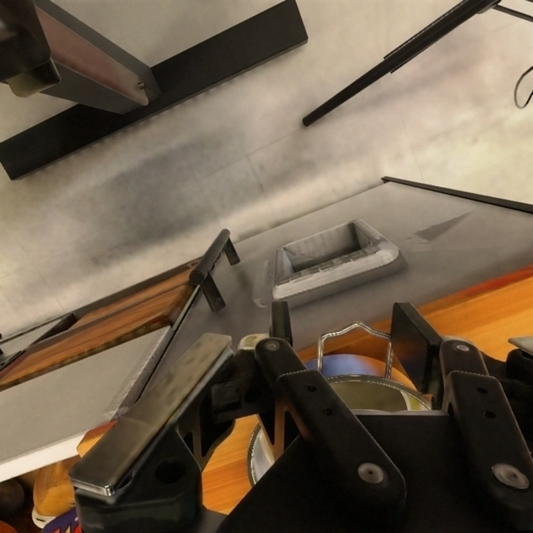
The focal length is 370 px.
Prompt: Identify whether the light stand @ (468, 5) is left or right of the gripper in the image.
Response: That's right.

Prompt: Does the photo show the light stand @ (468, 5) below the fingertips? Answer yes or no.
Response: No.

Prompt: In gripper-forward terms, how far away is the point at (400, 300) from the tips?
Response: 8.0 centimeters in the pointing direction.

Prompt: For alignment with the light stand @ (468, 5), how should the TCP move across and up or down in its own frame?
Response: Shift 19.1 centimeters right and 22.2 centimeters up.

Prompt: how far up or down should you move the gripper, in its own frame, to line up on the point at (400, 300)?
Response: It's 2.6 centimeters down in the gripper's frame.

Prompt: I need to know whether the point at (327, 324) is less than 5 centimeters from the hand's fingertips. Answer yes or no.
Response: no

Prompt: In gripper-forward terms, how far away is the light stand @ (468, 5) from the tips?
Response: 33.6 centimeters from the fingertips.

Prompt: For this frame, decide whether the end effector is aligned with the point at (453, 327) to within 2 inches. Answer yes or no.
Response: no

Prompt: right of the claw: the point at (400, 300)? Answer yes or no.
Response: yes

